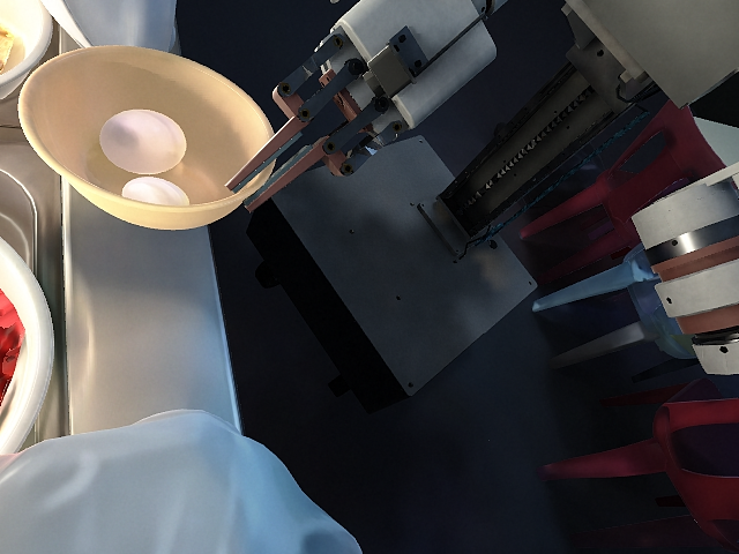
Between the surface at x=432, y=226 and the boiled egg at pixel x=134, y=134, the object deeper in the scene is the surface at x=432, y=226.
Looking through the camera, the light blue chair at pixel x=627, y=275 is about 57.9 inches away.
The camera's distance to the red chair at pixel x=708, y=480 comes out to 40.7 inches.
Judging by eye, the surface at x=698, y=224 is 11.8 inches from the camera.
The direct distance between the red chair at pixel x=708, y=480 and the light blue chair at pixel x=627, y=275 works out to 26.1 inches.
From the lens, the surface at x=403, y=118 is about 11.9 inches away.
